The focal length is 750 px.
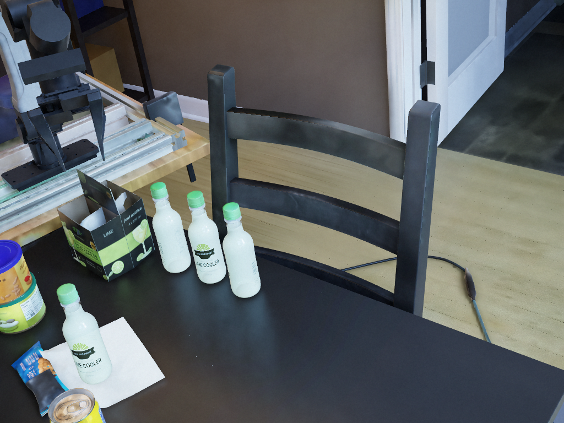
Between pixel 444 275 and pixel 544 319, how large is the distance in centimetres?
33.1

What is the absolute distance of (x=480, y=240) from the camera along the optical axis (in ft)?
7.989

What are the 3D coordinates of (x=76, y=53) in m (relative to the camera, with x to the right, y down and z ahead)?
(-0.297, -0.228, 1.079)

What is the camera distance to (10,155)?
5.425ft

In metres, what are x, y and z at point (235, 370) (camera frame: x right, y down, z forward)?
(-0.067, 0.227, 1.069)

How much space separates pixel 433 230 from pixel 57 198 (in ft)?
4.505

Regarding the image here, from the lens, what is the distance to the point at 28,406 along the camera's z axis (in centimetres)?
106.0

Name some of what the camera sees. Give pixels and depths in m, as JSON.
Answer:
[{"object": "green capped bottle", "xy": [246, 272], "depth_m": 1.164}, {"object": "black chair", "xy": [411, 234], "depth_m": 1.111}, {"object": "snack wrapper", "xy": [49, 383], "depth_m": 1.076}]

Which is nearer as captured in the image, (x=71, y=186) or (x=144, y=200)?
(x=71, y=186)

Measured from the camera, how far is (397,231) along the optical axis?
1.133 m

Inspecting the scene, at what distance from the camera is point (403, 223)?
1112 mm

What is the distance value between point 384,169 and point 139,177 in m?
0.673

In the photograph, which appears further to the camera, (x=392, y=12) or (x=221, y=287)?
(x=392, y=12)

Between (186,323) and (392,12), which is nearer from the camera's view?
(186,323)

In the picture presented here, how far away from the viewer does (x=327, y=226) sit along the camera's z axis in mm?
1231

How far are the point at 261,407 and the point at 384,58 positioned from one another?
189.3 cm

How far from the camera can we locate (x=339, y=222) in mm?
1211

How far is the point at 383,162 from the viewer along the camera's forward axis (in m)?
1.112
